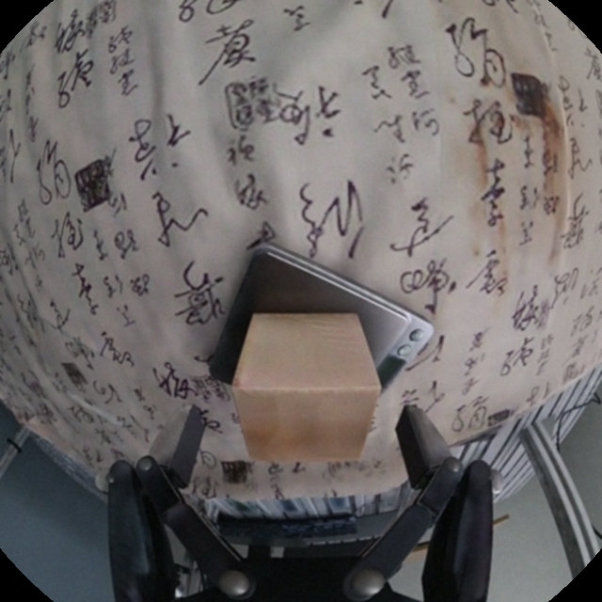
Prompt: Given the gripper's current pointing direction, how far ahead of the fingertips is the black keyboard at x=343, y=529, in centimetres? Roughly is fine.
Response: Roughly 3 centimetres ahead of the tips.

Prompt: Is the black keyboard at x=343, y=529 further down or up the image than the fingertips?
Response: In the image, the black keyboard at x=343, y=529 appears further down.

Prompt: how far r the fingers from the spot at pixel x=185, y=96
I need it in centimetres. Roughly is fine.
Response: The fingertips are 17 centimetres from the spot at pixel x=185, y=96.

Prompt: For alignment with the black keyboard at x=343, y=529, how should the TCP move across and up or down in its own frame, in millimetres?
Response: In the end effector's frame, pointing the fingers straight at the black keyboard at x=343, y=529 calls for a shift of 78 millimetres right and 425 millimetres down.

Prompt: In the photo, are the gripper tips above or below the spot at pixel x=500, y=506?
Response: In the photo, the gripper tips are above the spot at pixel x=500, y=506.

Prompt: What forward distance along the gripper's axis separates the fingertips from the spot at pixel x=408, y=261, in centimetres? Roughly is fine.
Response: Close to 5 centimetres.

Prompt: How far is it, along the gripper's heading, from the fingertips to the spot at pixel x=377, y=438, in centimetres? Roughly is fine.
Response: About 5 centimetres along the axis.

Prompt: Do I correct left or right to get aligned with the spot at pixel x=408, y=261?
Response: Going by the photo, right.

